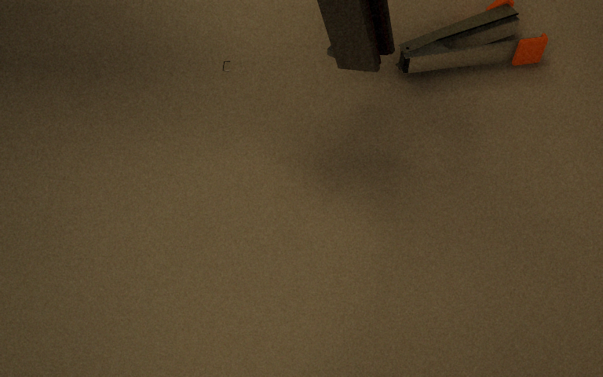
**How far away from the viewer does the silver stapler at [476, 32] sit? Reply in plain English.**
It's 36.2 centimeters away.

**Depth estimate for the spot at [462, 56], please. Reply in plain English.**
Maybe 35.4 centimeters.

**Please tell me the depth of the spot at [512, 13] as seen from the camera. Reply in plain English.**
Depth: 37.0 centimeters.

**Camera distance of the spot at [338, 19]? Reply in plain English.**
Close to 28.2 centimeters.

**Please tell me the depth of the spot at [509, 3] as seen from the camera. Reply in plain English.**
Its depth is about 37.6 centimeters.

